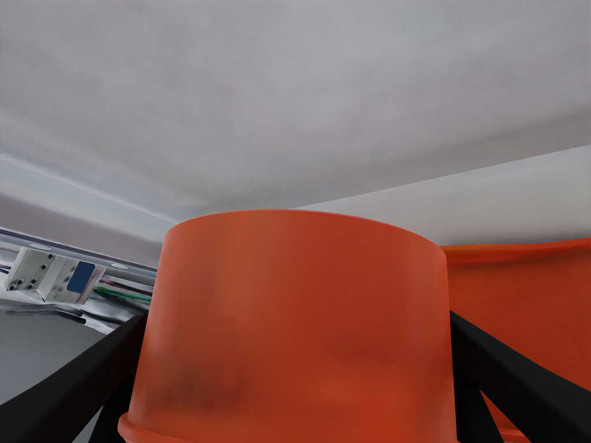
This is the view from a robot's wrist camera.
How far off is the spot at pixel column 227, row 57 from whoever took this picture?
(A) 28.2 cm (B) 17.1 cm
Answer: B
Measure the straight-line distance from the spot at pixel column 227, row 57 to the spot at pixel column 329, row 321.
(A) 14.1 cm (B) 3.7 cm (C) 7.2 cm
Answer: A
Work out how far the spot at pixel column 581, row 385 is from the spot at pixel column 547, row 214.
(A) 4.2 cm (B) 6.7 cm
Answer: B
Tell me the distance between the spot at pixel column 531, row 408 and the spot at pixel column 549, row 86.
(A) 15.3 cm (B) 9.6 cm
Answer: A
Which is farther from the spot the photo was taken from, the spot at pixel column 547, row 214 or the spot at pixel column 165, row 349?
(A) the spot at pixel column 165, row 349 (B) the spot at pixel column 547, row 214
Answer: B
Between the spot at pixel column 531, row 408 and the spot at pixel column 549, row 86, how much farther out is the latter?
(A) 10.2 cm (B) 7.1 cm
Answer: A
how far away is the spot at pixel column 581, row 385 from the camera in this shot
(A) 13.5 cm (B) 7.6 cm
Answer: A
Check: the spot at pixel column 329, row 321 nearer than 5.2 cm to camera?
(A) No (B) Yes
Answer: A
